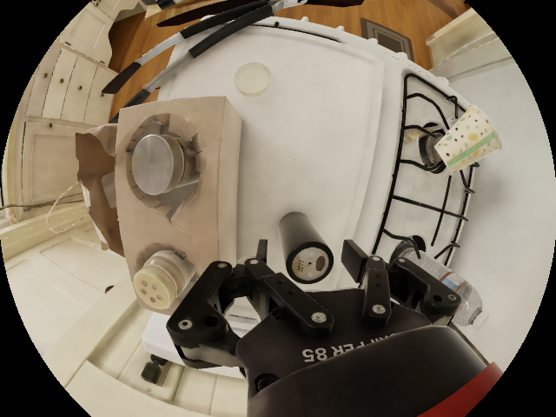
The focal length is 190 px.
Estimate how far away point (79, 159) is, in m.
0.242
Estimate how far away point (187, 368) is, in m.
0.228
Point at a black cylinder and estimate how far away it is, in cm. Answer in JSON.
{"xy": [319, 259], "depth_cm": 14.1}
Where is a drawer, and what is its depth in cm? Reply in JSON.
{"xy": [81, 115], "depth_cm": 69.2}
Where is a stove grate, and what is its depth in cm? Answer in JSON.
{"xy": [399, 155], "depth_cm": 25.2}
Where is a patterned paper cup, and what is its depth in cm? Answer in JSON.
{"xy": [479, 135], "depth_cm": 15.6}
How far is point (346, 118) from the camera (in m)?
0.201
